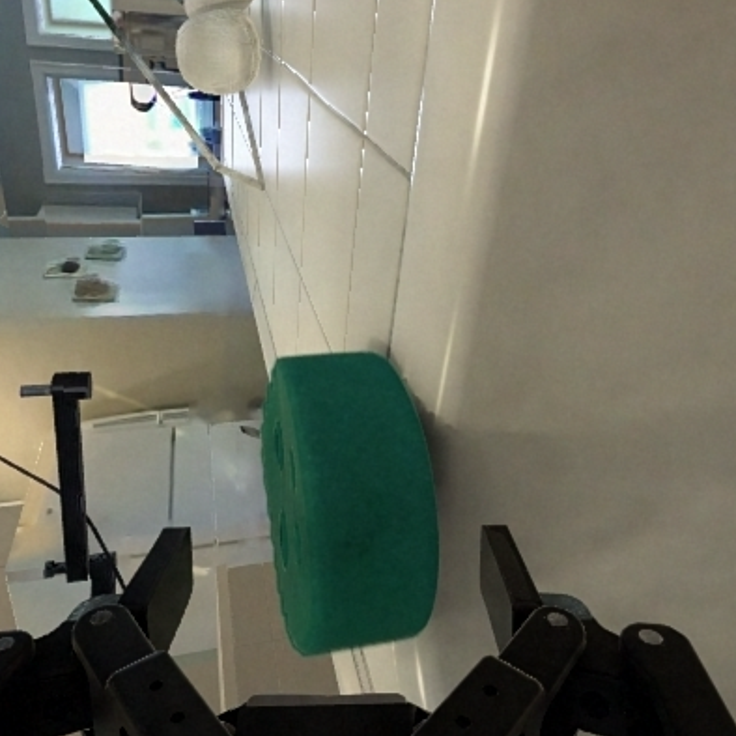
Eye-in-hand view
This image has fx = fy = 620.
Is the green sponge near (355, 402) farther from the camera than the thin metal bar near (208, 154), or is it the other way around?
The thin metal bar
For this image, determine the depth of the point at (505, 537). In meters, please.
0.18 m
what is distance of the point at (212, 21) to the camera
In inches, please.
17 in
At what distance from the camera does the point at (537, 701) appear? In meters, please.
0.12 m
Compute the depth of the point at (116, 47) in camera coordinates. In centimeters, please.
80 cm
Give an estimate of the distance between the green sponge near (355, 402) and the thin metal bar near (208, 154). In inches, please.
16 in
